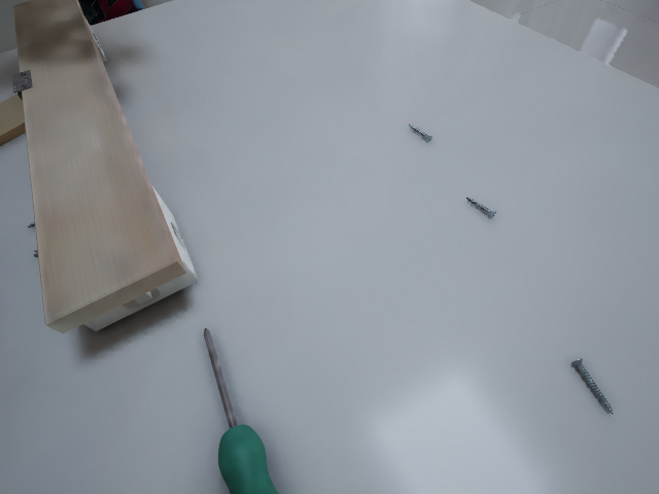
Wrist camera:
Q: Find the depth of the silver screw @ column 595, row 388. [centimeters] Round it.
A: About 22 cm from the camera.
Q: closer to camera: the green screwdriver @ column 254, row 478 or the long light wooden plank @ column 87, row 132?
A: the green screwdriver
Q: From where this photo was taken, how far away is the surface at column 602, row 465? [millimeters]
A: Somewhere near 200 mm.
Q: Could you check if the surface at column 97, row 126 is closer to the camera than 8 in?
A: no
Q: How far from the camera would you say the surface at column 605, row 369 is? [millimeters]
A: Roughly 228 mm.
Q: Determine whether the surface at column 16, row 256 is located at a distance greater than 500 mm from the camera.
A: no
